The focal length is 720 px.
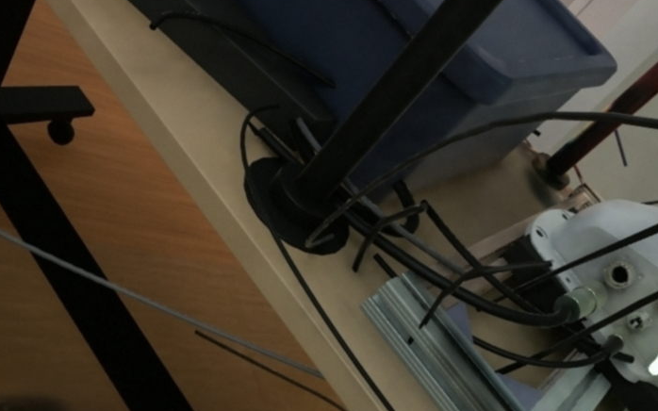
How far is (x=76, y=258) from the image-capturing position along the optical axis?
3.949 ft

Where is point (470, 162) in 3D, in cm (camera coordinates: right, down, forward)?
(15.5, -4.6, 79.4)

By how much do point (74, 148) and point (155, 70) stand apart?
1112mm

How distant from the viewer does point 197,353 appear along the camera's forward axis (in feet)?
4.70

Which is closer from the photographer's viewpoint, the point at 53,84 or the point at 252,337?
the point at 252,337

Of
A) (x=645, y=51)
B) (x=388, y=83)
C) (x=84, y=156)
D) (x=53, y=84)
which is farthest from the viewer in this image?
(x=53, y=84)

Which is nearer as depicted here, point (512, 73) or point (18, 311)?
point (512, 73)

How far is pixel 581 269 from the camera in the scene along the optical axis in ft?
2.17

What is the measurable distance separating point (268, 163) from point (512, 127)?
0.30 meters

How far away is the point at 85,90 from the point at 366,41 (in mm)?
1345

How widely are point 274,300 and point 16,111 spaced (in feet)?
3.48

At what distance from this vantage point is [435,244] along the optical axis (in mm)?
690

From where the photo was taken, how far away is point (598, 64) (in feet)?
2.54

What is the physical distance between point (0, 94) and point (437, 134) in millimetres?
1084

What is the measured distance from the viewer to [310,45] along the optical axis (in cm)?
65.4

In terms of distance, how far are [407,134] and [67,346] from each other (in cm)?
90.1

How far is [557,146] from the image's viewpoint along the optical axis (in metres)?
1.57

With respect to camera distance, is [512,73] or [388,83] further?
[512,73]

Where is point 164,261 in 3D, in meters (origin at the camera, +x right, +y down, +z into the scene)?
(-0.358, 0.122, 1.554)

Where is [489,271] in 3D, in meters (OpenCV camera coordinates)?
(0.108, 0.044, 0.485)

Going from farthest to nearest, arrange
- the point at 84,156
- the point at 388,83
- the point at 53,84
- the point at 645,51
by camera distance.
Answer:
1. the point at 53,84
2. the point at 84,156
3. the point at 645,51
4. the point at 388,83

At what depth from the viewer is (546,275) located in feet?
2.08

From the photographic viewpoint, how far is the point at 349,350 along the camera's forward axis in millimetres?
501
